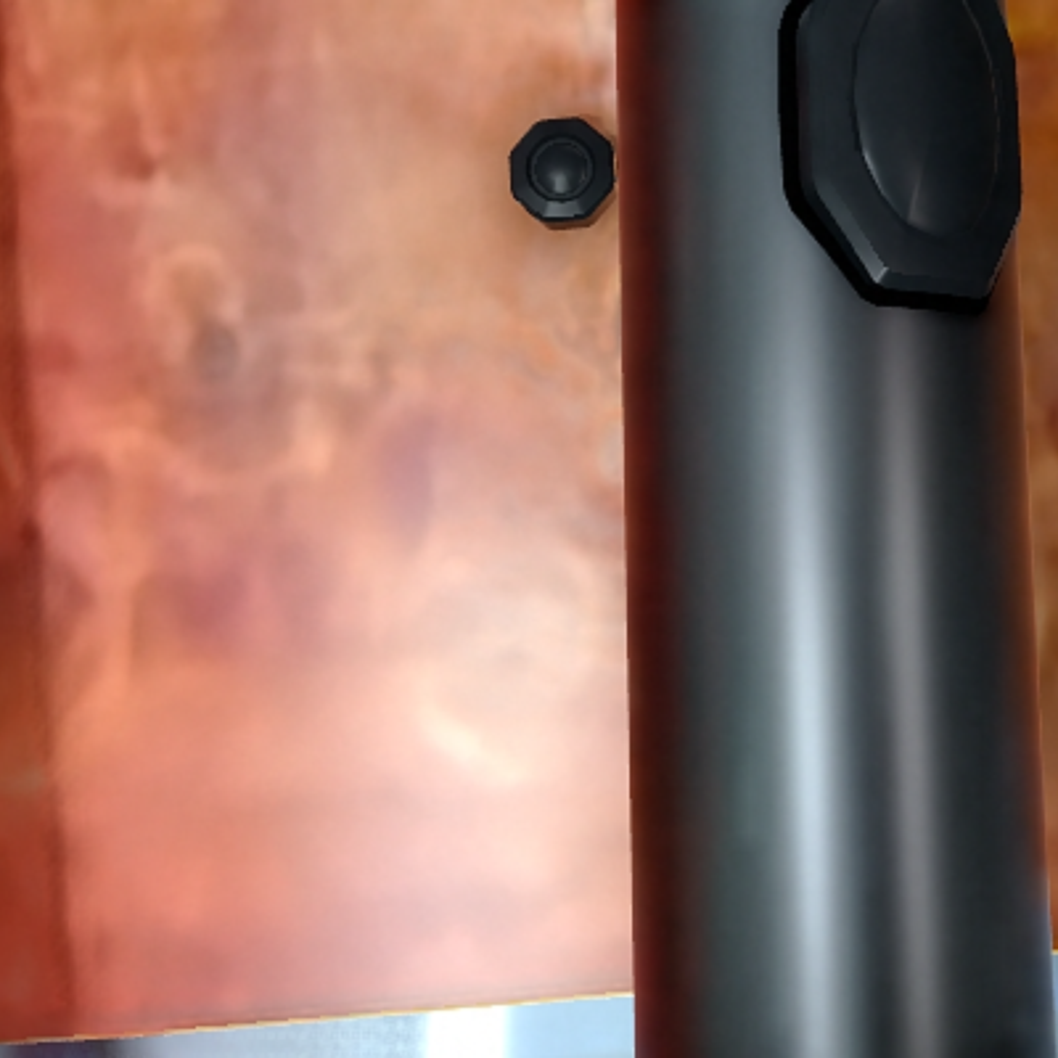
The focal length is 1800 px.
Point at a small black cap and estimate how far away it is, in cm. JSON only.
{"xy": [554, 191], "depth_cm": 24.2}
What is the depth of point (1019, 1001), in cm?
10.3
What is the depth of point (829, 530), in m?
0.102
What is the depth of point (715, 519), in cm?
10.4
